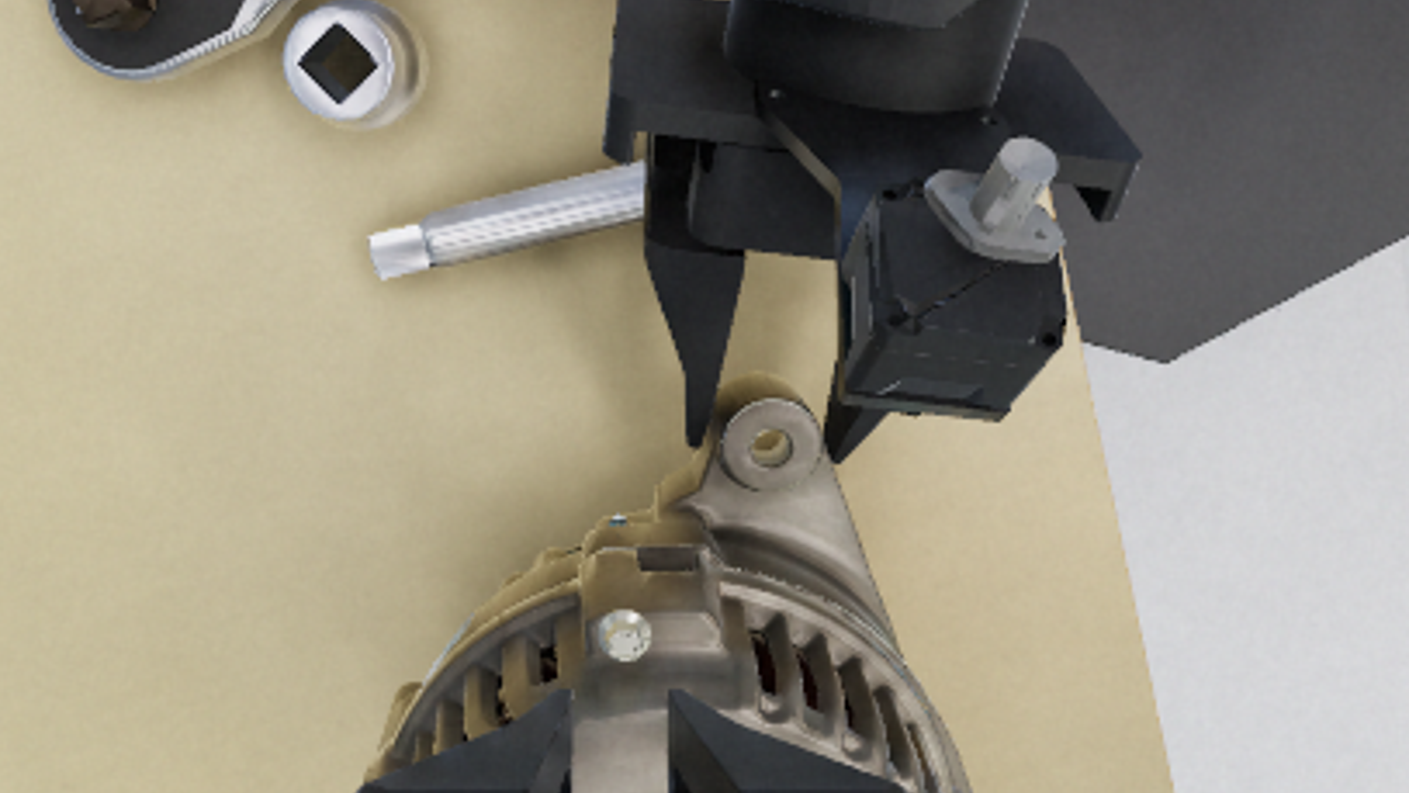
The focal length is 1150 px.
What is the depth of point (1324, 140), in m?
0.812
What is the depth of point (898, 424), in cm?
34.0
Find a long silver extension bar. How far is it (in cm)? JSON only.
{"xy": [451, 233], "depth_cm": 30.9}
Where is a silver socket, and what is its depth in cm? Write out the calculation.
Pixel: (389, 57)
Endpoints: (308, 13), (408, 114)
Size in pixels = sqrt((408 - 308)^2 + (114 - 13)^2) = 142 px
Physical size ≈ 3.7 cm
Distance from the camera = focal length * physical size / size in pixels = 1150 * 3.7 / 142 = 30.0 cm
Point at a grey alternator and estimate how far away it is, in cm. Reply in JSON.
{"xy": [808, 548], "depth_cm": 28.6}
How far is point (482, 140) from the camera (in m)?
0.318
